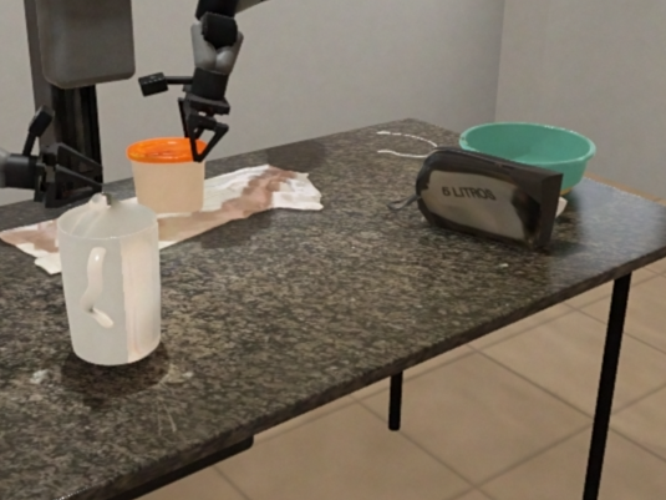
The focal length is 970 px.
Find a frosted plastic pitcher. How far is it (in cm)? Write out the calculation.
Location: (100, 302)
Endpoints: (105, 192), (115, 363)
Apparent size = √((115 − 105)² + (363 − 192)²) = 171 px
Real size ≈ 22.7 cm
Distance from the camera = focal length × real size ÷ apparent size = 970 × 22.7 ÷ 171 = 128.8 cm
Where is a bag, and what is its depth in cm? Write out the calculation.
Location: (477, 201)
Endpoints: (415, 179), (556, 214)
Apparent size = √((556 − 415)² + (214 − 179)²) = 145 px
Real size ≈ 24.6 cm
Distance from the camera = focal length × real size ÷ apparent size = 970 × 24.6 ÷ 145 = 164.6 cm
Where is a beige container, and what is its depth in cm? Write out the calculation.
Location: (166, 186)
Endpoints: (135, 187), (204, 187)
Apparent size = 204 − 135 = 69 px
Real size ≈ 11.1 cm
Distance from the camera = focal length × real size ÷ apparent size = 970 × 11.1 ÷ 69 = 156.0 cm
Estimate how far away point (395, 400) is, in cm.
242.9
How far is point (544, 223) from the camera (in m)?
1.613
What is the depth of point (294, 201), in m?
1.752
